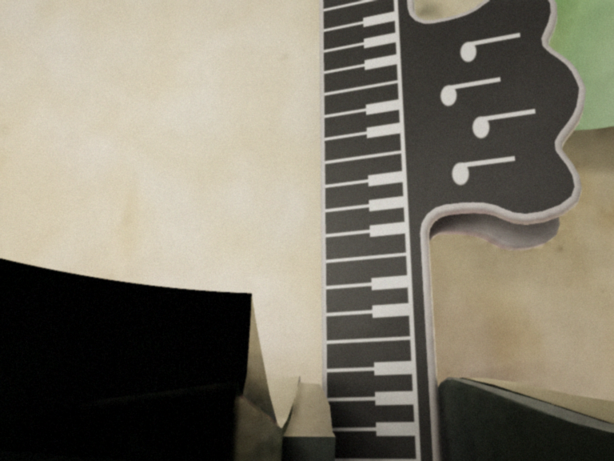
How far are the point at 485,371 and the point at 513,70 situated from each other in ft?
0.33

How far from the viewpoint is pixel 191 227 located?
0.20m

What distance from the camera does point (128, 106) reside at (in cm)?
20.2

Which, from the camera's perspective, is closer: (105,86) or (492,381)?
(492,381)

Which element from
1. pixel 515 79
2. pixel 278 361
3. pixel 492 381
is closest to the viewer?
pixel 492 381

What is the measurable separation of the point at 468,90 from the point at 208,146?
0.10m

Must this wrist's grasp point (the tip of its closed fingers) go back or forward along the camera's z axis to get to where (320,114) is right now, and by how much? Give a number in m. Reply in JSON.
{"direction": "forward", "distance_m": 0.019}

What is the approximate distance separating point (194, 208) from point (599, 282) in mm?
119

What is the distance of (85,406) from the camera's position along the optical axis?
2.6cm

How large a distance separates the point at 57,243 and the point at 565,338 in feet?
0.49

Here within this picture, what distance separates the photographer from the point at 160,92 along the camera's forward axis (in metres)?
0.20

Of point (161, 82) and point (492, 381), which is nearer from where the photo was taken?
point (492, 381)

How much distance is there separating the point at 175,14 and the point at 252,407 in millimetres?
203

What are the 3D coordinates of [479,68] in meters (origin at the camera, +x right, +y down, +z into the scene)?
(0.030, -0.028, 0.116)

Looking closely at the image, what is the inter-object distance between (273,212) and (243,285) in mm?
23

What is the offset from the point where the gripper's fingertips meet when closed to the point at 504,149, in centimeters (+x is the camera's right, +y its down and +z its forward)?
(2.1, -3.4, 0.5)

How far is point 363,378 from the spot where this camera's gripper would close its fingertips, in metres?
0.005

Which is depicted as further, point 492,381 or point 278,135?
point 278,135

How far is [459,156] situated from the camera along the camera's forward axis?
11.3 cm

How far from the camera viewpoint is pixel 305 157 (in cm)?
19.8

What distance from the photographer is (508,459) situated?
72 millimetres

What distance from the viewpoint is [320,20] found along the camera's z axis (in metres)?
0.13

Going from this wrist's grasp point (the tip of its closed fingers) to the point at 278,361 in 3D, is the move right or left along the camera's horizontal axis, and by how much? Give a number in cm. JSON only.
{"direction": "left", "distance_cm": 2.0}

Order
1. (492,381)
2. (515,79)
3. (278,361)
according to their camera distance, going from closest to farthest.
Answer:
(492,381) < (515,79) < (278,361)

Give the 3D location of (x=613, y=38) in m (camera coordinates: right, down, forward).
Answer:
(0.079, -0.049, 0.170)

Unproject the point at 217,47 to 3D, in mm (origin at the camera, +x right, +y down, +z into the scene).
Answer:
(-27, -56, 204)

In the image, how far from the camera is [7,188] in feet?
0.65
